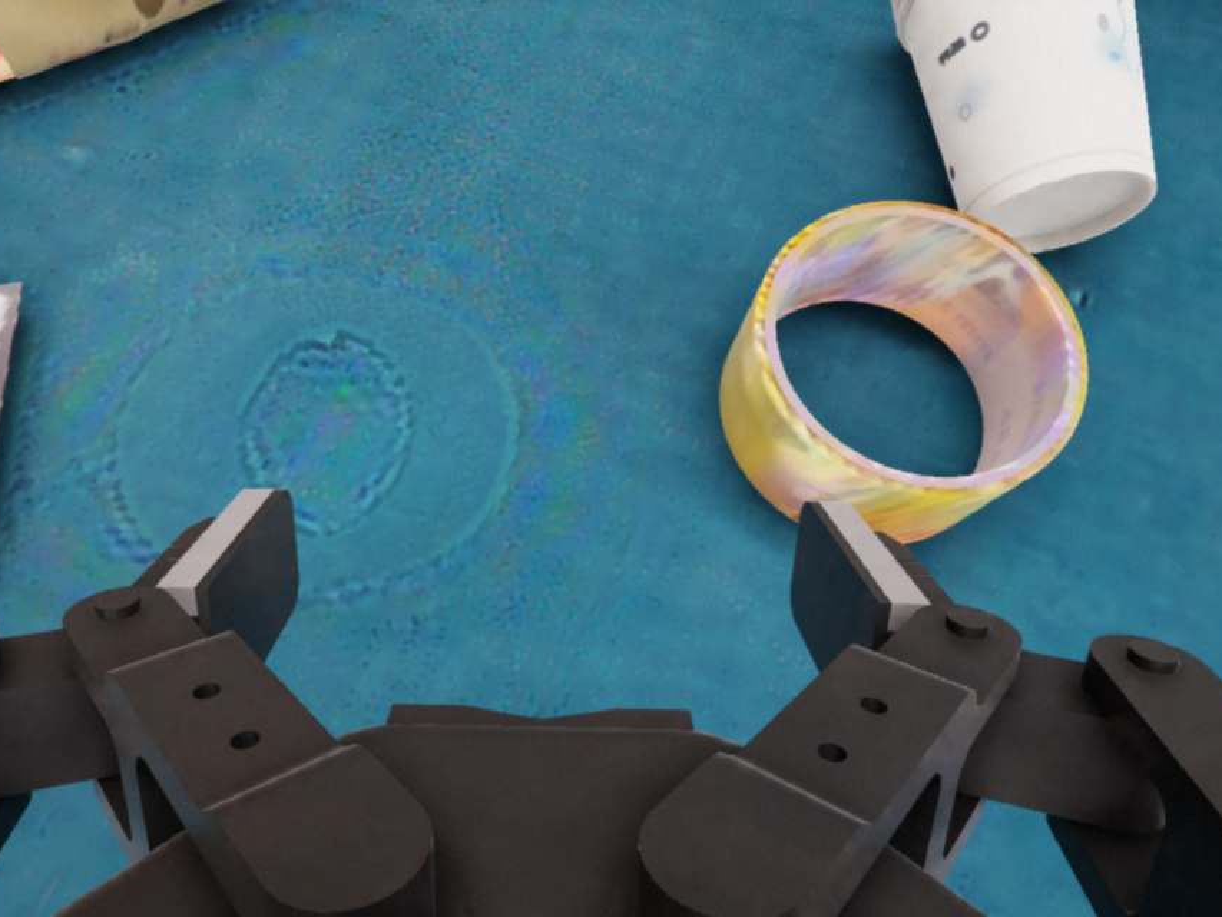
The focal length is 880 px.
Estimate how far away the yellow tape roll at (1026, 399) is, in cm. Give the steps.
True span: about 10.0 cm
Opposite edges: (737, 463), (1046, 272)
Span in pixels = sqrt((1046 - 737)^2 + (463 - 272)^2) = 363 px
Depth = focal length * true span / span in pixels = 880 * 10.0 / 363 = 24.2 cm
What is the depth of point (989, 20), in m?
0.27
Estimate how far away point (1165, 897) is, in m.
0.08
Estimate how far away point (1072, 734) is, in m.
0.10
